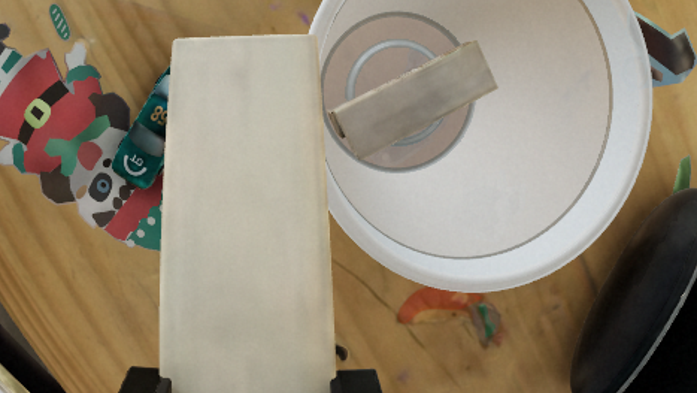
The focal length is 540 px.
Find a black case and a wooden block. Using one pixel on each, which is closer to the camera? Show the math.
Black case: pixel (627, 366), depth ≈ 24.0 cm
Wooden block: pixel (226, 195), depth ≈ 7.9 cm
Compare the depths: 7.9 < 24.0
Answer: wooden block
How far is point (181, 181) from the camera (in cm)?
8.0
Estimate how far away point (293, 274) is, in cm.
7.4
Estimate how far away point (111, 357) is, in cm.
29.7
